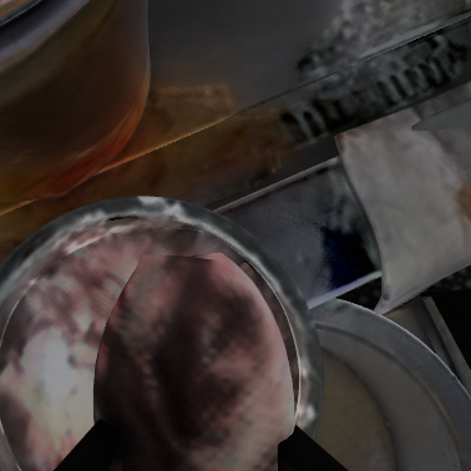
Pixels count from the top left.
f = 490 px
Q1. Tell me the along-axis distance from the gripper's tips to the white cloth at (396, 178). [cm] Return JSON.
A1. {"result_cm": 19.4}

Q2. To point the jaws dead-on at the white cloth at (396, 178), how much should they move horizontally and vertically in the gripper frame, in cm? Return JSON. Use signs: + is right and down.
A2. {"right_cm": 13.2, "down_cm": -2.4}

